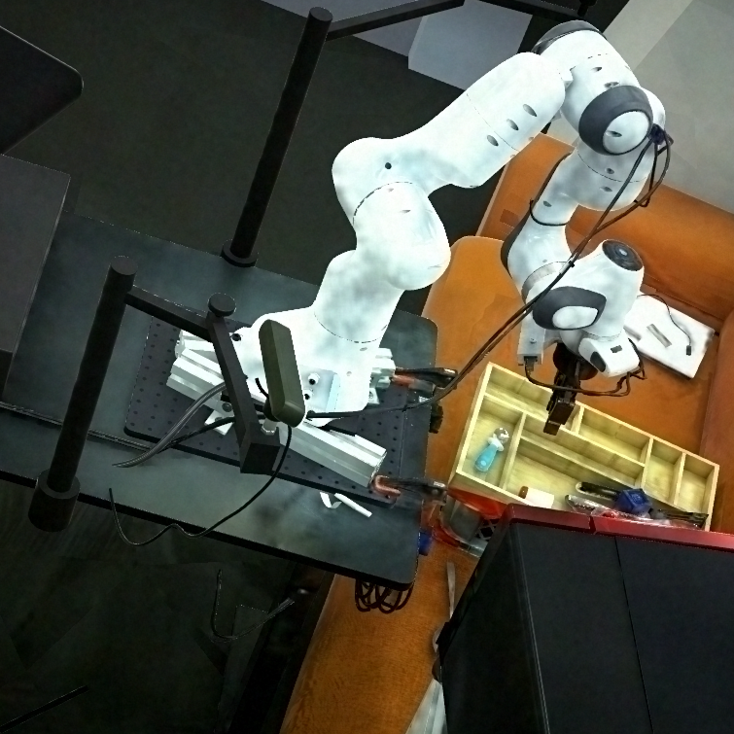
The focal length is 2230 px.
(1) Of the surface at (41, 401) and the surface at (515, 441), which has the smaller depth?
Solution: The surface at (41, 401).
(2) What depth does the camera see the surface at (654, 137) at? Report lengths in m. A rough figure will do.
Solution: Approx. 3.0 m.
(3) What distance is the surface at (370, 456) from the camera at? Report lengths in m. A rough figure will do.
Solution: Approx. 3.2 m.
(4) I want to know how far the surface at (400, 618) is from the camera. Report lengths in m. A rough figure will do.
Solution: Approx. 3.6 m.
(5) Depth of the surface at (408, 169) minus depth of the surface at (638, 707)? Report lengths in m. A rough figure will do.
Solution: Approx. 0.7 m.
